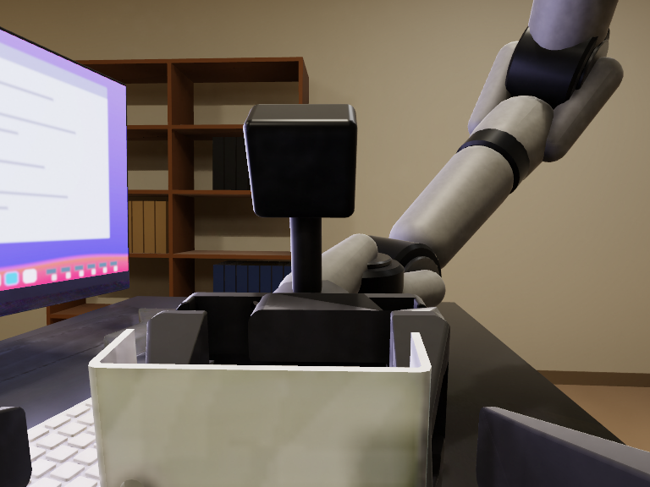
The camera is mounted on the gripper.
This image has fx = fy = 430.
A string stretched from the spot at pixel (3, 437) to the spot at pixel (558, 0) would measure 451 mm.
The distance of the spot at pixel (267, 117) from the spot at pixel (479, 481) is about 128 mm.
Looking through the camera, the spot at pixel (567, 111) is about 390 mm away.
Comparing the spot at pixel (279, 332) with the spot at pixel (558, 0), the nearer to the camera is the spot at pixel (279, 332).
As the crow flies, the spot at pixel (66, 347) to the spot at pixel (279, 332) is 619 mm.
